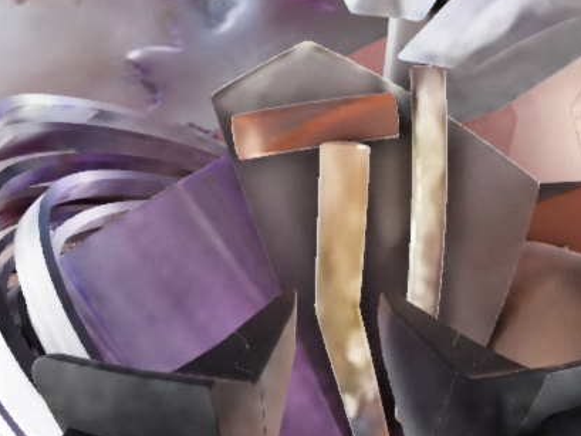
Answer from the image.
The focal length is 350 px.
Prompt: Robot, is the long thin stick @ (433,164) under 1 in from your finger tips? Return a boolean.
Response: False

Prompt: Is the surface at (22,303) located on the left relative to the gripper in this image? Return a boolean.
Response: True

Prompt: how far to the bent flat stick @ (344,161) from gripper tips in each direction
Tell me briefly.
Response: Go 0.1 in right, 1.7 in up and 1.1 in forward.

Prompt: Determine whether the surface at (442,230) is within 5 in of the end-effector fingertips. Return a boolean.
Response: True

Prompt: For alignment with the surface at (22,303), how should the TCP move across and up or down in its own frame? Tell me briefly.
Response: The gripper should go 8.4 in left and 1.8 in down.

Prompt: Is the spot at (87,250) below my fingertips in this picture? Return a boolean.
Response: False.

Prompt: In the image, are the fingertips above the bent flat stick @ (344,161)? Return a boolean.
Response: False.

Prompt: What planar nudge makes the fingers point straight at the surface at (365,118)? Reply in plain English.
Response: 0.5 in right and 2.3 in up to line up with the surface at (365,118).

